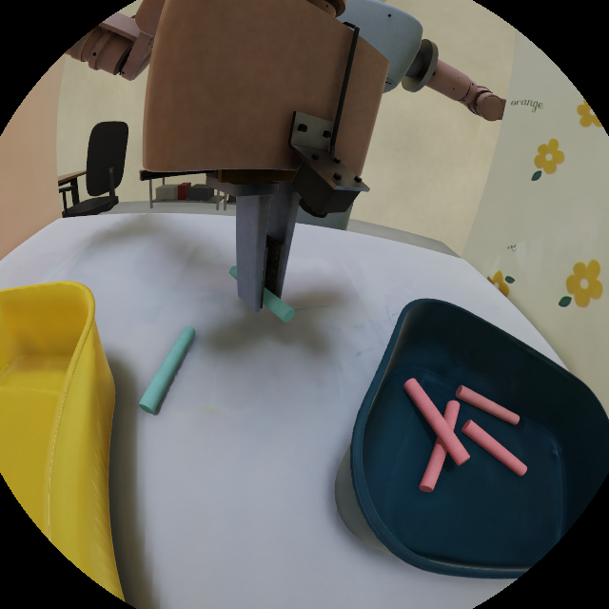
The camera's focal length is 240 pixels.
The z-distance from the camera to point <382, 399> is 15.1 centimetres.
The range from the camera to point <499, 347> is 13.9 centimetres.
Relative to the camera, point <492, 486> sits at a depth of 9.3 centimetres.
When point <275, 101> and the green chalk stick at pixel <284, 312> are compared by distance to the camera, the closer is point <275, 101>.
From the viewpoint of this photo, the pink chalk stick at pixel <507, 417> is 13.5 centimetres away.
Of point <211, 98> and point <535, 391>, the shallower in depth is point <211, 98>.
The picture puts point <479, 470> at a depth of 10.5 centimetres.
